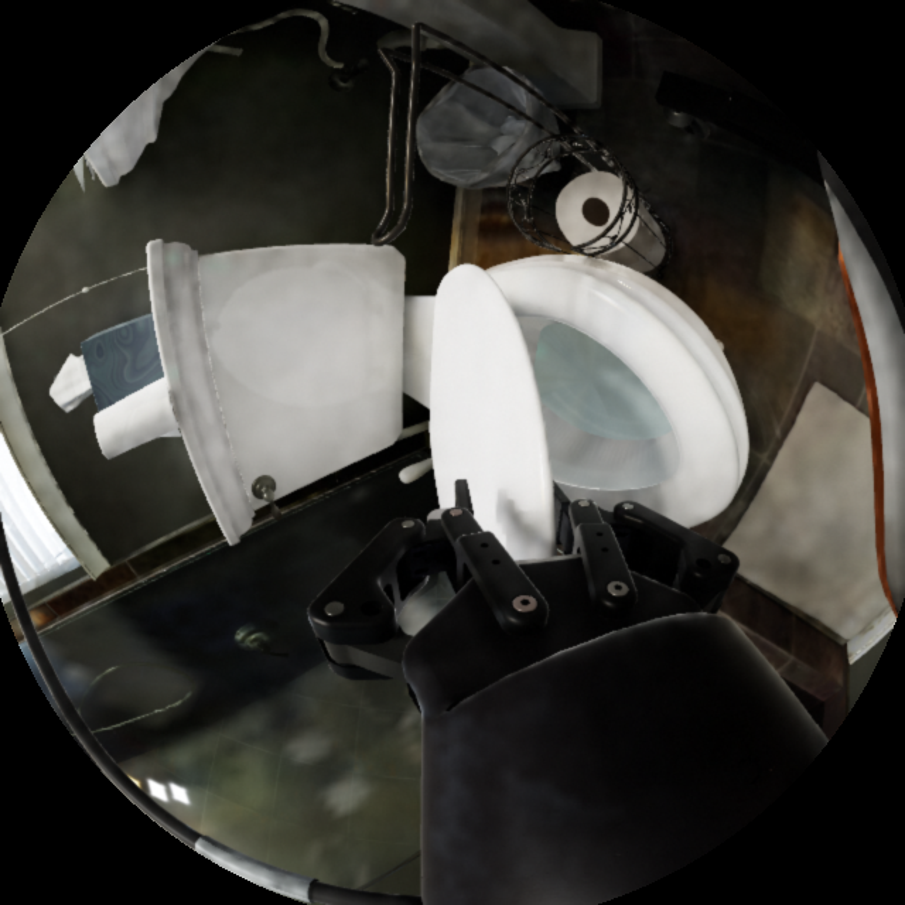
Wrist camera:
Q: In this camera frame, is the toilet tank lid at pixel <195, 413> above or below where the gripper is pointing, i.e. should it move up or down?
A: up
Q: Point the gripper at the wire tissue holder stand at pixel <407, 173>: going by the camera picture, up or down?
A: up
Q: How much left-right adjustment before the fingers are lined up with the toilet tank lid at pixel <195, 413> (cm)? A rough figure will do.
A: 35 to the left
